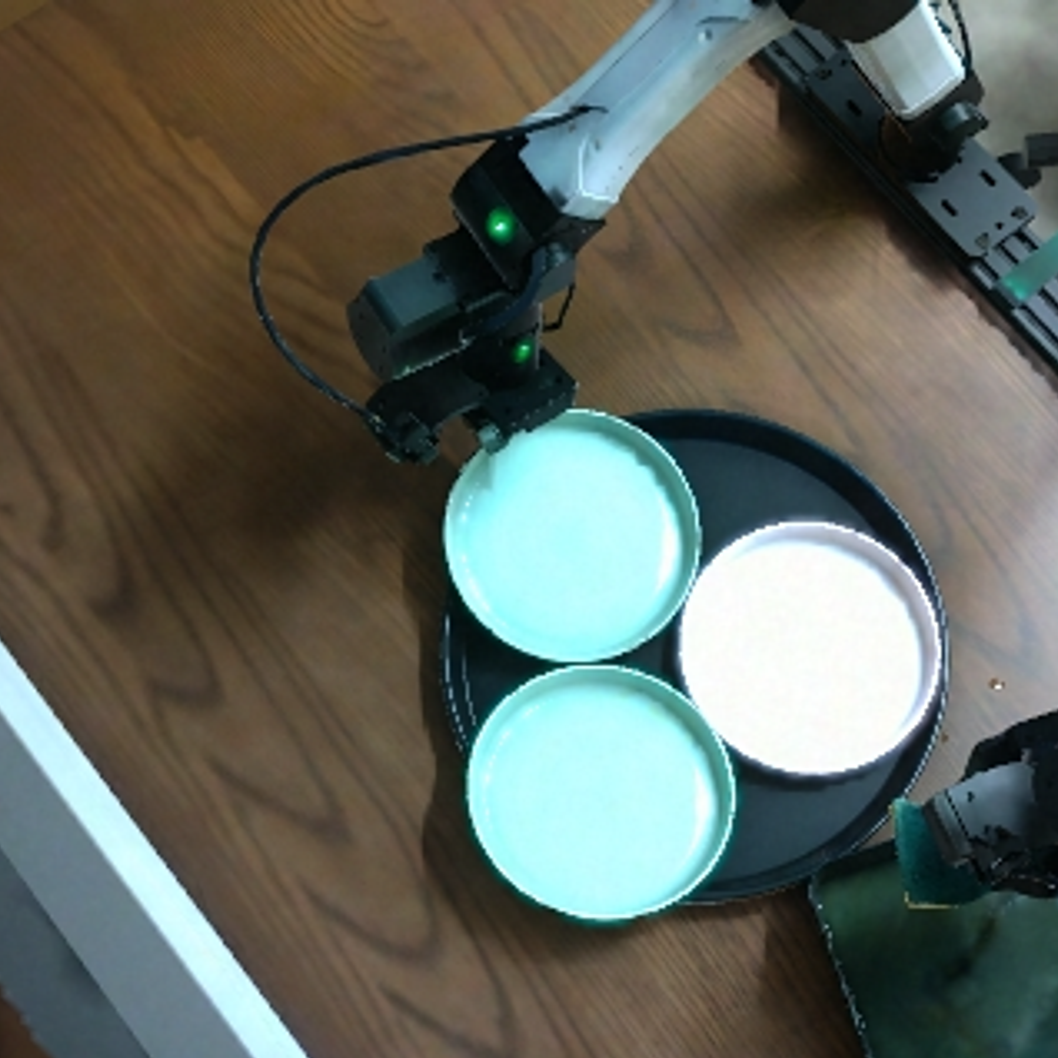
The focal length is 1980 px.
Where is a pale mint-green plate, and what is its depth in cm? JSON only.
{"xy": [590, 750], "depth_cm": 138.9}
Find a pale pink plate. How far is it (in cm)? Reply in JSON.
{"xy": [836, 603], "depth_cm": 143.5}
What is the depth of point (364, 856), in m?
1.379
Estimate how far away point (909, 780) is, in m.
1.375
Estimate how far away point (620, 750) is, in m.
1.392
